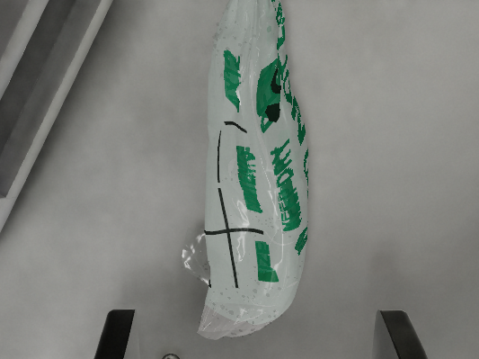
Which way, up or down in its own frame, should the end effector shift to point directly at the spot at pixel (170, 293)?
down
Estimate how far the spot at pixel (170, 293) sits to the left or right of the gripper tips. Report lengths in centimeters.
2.7 to the left
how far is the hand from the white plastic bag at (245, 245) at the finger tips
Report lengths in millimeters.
44
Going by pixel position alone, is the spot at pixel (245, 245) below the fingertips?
No
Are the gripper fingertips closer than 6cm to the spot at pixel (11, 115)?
No
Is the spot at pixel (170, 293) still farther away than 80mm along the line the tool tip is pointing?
No
